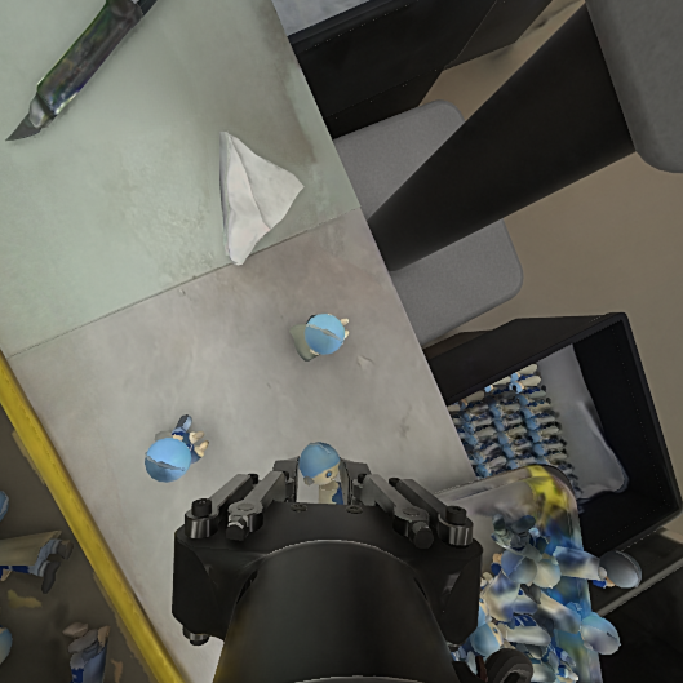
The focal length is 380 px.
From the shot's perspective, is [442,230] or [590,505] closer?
[442,230]

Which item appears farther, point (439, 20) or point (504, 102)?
point (439, 20)

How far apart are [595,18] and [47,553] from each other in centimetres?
50.6

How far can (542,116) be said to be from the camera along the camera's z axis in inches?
14.52

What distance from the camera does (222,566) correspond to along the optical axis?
0.315 feet

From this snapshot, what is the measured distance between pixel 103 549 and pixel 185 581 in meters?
0.182

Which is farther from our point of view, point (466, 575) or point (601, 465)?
point (601, 465)

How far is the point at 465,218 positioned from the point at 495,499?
0.369m

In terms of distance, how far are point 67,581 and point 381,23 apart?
0.828 metres

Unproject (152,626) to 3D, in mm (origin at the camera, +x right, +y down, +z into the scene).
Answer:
(-129, 195, 241)

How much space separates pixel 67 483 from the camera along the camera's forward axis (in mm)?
225

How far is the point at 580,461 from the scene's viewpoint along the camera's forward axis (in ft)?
2.593

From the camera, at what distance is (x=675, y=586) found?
77.5cm

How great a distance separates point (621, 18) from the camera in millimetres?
279

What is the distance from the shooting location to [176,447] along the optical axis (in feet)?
0.647

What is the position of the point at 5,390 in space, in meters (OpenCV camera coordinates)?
(-0.202, 0.030, 0.216)

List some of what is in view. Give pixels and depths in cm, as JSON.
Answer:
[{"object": "white tissue", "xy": [253, 176], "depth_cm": 27.0}, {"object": "utility knife", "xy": [91, 43], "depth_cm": 23.9}]

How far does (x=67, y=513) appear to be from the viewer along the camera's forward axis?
22.3 centimetres
